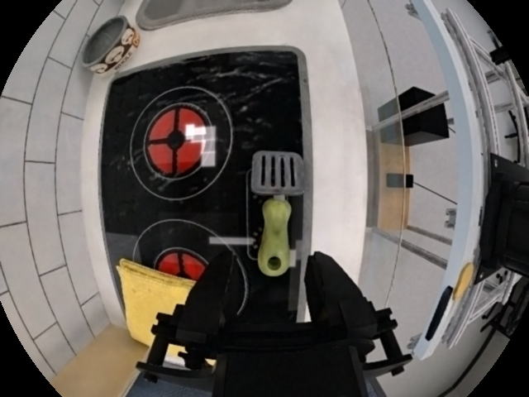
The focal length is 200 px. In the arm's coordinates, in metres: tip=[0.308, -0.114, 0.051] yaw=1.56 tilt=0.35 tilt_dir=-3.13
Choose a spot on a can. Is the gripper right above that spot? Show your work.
Can: pixel (108, 44)
Where the gripper would land: (271, 250)
Error right in the picture ~ -0.160 m
Error up in the picture ~ 0.187 m
Picture right, in the arm's axes = (cos(yaw), sin(yaw)) = (cos(1.56), sin(1.56)) = (0.011, 1.000)
Picture up, in the arm's axes = (-sin(yaw), cos(yaw)) = (-1.000, 0.011)
Move = error right * picture right + error up * picture up = -0.160 * (0.011, 1.000) + 0.187 * (-1.000, 0.011) = (-0.189, -0.158) m
Target = tip + move = (0.308, -0.114) + (-0.189, -0.158) = (0.119, -0.272) m
Length of the move = sqrt((-0.189)**2 + (-0.158)**2) = 0.246 m
Lined up (within 0.02 m)? 0.246 >= 0.02, so no
